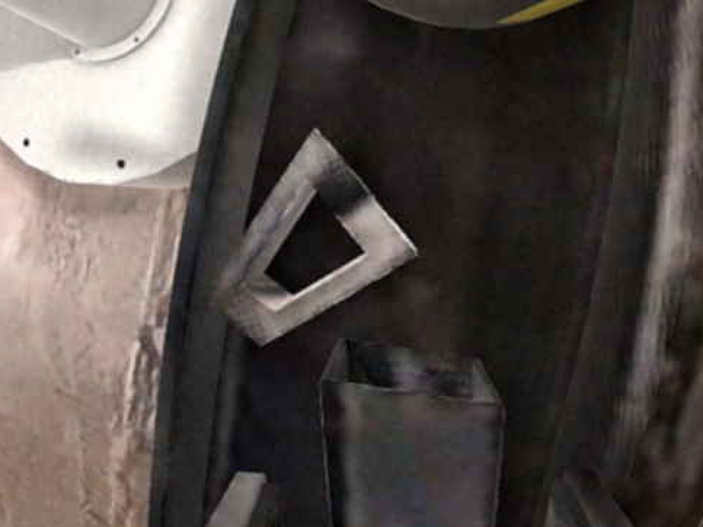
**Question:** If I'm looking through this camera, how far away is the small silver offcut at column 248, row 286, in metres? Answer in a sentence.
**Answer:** From the viewpoint of this photo, the small silver offcut at column 248, row 286 is 0.090 m away.

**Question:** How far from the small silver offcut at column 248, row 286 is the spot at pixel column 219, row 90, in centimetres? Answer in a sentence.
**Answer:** A string stretched from the spot at pixel column 219, row 90 to the small silver offcut at column 248, row 286 would measure 3.1 cm.

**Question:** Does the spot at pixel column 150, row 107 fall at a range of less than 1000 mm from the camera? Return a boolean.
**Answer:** true

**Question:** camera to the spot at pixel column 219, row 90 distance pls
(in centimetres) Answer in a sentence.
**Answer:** From the lens, the spot at pixel column 219, row 90 is about 7.8 cm away.

